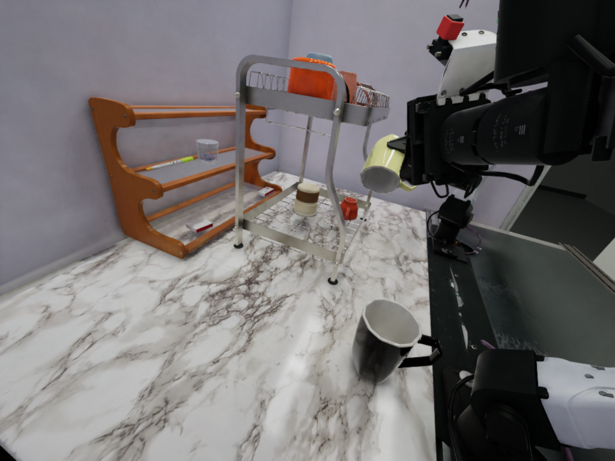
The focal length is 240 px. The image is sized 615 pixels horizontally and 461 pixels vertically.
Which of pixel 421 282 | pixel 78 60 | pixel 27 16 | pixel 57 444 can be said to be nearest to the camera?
pixel 57 444

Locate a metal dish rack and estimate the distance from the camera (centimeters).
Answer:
[266,97], 45.4 centimeters

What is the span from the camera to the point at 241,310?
46.7cm

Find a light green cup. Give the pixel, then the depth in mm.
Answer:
[385,176], 564 mm

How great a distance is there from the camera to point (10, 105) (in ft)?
1.26

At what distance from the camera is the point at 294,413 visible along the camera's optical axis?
33.3cm

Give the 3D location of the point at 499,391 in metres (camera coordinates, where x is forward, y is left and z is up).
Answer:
(0.253, -0.200, -0.167)

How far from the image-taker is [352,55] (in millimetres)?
964

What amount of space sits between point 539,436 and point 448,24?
1.357 feet

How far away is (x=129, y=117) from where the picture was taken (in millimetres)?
442

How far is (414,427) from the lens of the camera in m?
0.34

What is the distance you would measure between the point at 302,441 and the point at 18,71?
26.97 inches

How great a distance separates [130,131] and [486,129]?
0.68 m

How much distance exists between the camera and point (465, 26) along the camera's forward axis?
2.661 ft

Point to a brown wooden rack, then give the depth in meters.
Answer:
(169, 225), 0.642 meters

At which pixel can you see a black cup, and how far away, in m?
(396, 330), 0.396 m

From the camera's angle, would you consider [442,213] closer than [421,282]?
No

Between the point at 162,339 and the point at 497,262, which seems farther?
the point at 497,262

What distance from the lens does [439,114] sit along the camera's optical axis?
0.874 feet

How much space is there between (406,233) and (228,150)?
684 mm

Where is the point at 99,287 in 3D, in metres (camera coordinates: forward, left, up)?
(0.464, 0.396, -0.109)
